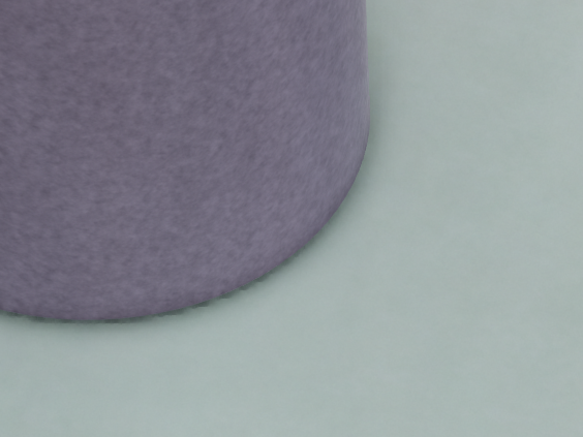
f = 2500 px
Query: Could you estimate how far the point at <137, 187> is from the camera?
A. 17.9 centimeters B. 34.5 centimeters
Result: B.
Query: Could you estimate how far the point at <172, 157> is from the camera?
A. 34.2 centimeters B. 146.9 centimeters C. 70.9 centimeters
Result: A.
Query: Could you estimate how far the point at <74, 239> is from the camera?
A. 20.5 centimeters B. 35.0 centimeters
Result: B.
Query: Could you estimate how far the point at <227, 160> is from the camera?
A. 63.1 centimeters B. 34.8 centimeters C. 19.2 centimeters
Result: B.
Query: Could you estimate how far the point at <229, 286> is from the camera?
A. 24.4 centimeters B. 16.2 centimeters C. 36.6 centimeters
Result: C.
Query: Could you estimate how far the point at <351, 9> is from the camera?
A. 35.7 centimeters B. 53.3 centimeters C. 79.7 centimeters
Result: A.
